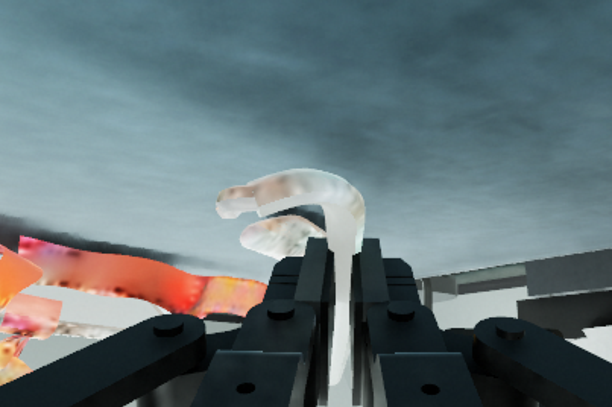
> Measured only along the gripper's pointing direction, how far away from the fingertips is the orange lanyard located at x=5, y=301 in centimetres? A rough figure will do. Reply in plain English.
Along where the gripper points, the separation between its tips and the orange lanyard located at x=5, y=301 is 6 cm.
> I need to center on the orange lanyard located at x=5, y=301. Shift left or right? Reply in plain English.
Relative to the end effector, the orange lanyard located at x=5, y=301 falls on the left.
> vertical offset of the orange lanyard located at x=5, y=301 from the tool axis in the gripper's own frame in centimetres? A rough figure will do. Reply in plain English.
In the end effector frame, the vertical misalignment between the approach axis and the orange lanyard located at x=5, y=301 is 3 cm down.
